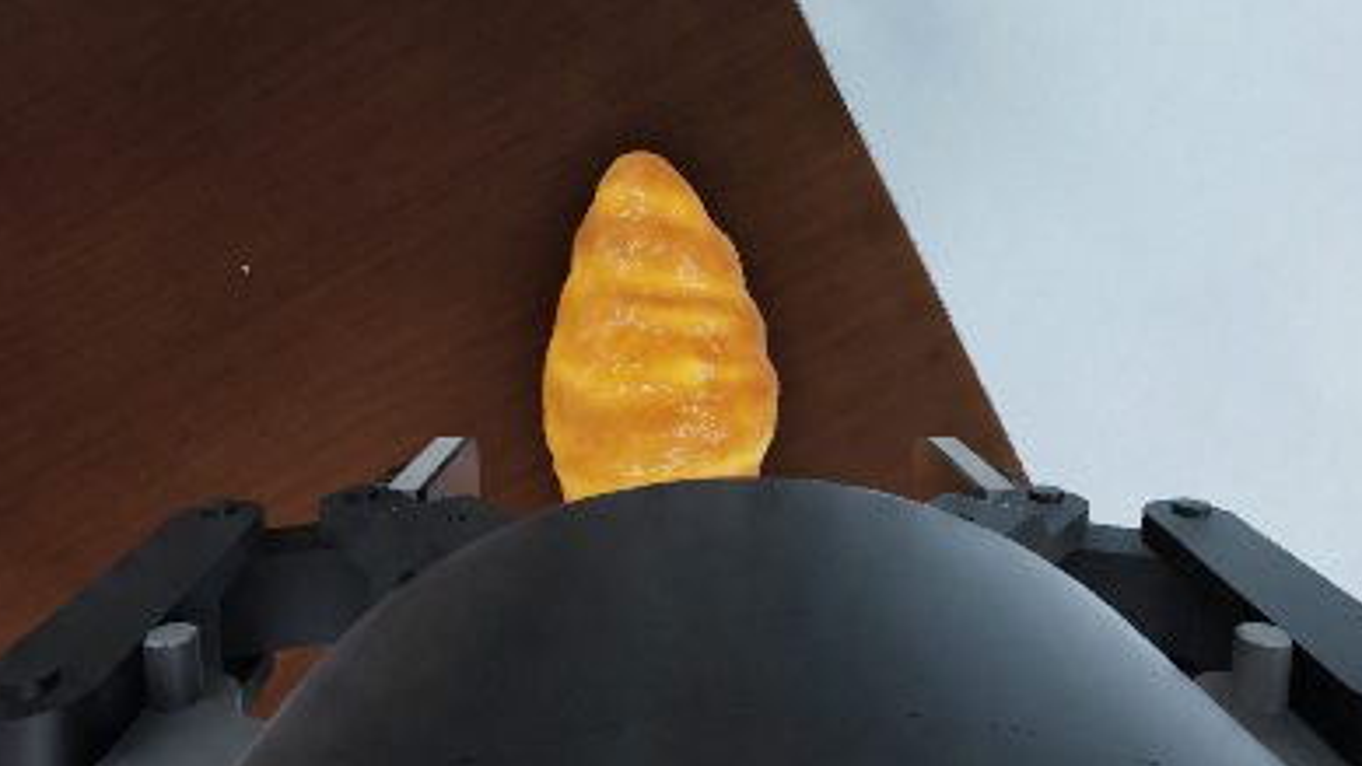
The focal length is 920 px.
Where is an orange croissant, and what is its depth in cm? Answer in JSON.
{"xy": [666, 403], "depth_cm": 25.6}
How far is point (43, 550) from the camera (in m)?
0.318
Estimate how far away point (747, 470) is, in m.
0.276
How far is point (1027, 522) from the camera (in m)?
0.113
